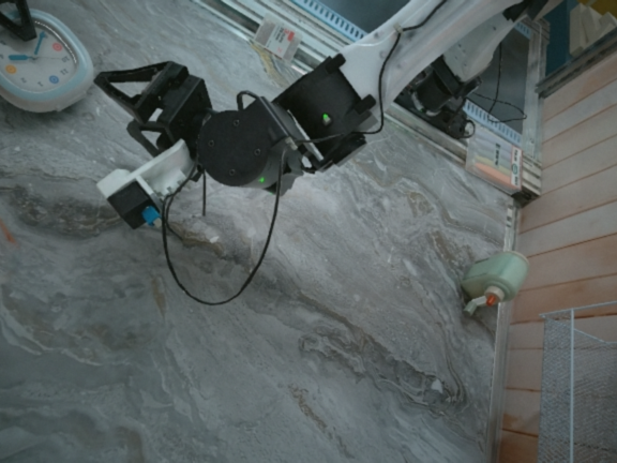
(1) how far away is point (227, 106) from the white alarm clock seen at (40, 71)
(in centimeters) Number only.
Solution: 22.1
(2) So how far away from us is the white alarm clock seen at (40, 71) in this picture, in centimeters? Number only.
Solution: 43.3
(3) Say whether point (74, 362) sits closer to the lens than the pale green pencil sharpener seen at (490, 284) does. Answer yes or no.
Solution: yes
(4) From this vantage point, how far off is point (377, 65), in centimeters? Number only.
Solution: 33.1
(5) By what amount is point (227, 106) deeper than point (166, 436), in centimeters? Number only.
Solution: 15.2
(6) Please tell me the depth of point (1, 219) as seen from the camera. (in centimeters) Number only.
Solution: 42.3
